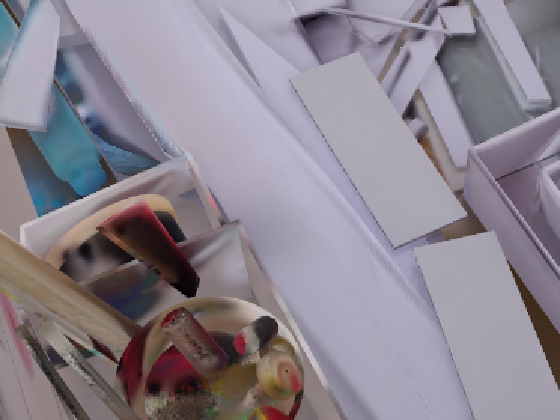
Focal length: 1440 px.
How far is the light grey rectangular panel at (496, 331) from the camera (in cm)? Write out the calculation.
Actual span ≈ 5.2 cm
Endpoints: (448, 349), (531, 319)
Span in pixels = √((531 - 448)² + (349 - 319)²) = 88 px
Distance = focal length · actual span / span in pixels = 1440 · 5.2 / 88 = 85.1 cm
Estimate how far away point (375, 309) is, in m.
0.84
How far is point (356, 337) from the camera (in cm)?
83.2
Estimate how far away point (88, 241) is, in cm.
82.2
